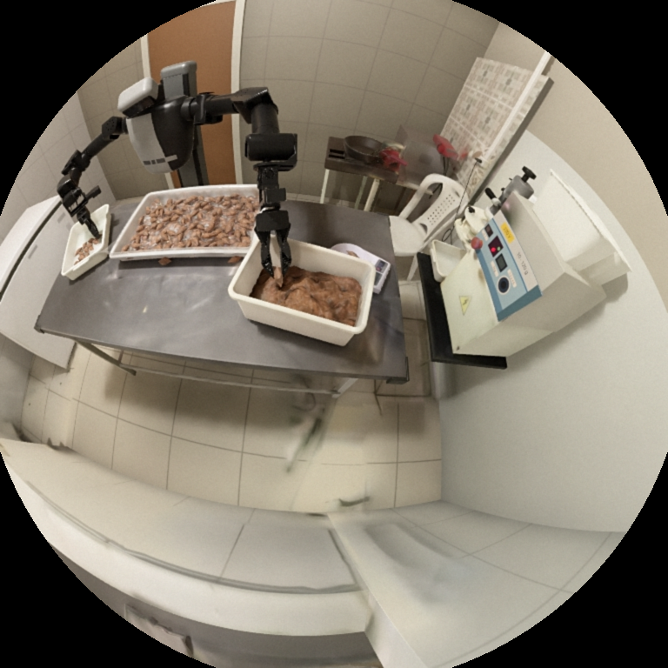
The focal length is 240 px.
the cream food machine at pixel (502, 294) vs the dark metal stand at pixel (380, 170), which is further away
The dark metal stand
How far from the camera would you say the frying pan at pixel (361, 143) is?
Roughly 149.0 cm
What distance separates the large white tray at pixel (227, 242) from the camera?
Roughly 73.6 cm
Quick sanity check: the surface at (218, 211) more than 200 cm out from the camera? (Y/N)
N
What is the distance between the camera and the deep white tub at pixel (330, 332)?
Roughly 61.9 cm
